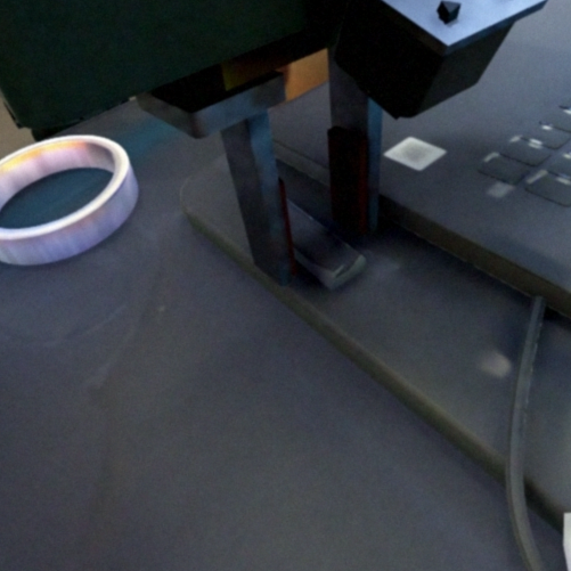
1. For the log: distance between the surface at [103, 212] and the white tape roll at [11, 171]?
8.5 centimeters
2. Please verify whether the lens is less than 18 centimeters from the white tape roll at [11, 171].
no
3. How far does the surface at [68, 162] lie from the point of view of this shot?
25.1 centimeters
4. Depth to the surface at [506, 251], please.
14.9 centimeters
5. Give me the range from the camera to the surface at [374, 363].
14.3 centimeters
6. How far does the surface at [252, 160] lie from the point of view of this shot?
11.6 centimeters
7. Is the surface at [103, 212] in excess of 10 centimeters from the lens?
yes
